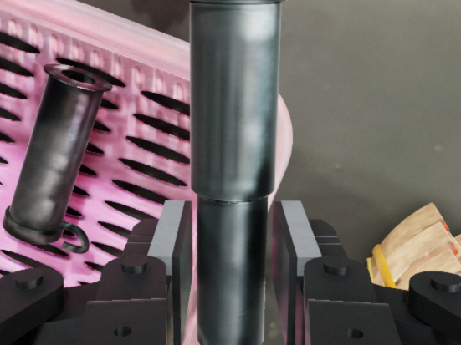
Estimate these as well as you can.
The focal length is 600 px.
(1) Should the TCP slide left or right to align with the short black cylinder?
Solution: left
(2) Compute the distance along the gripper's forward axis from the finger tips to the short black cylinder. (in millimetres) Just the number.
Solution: 119
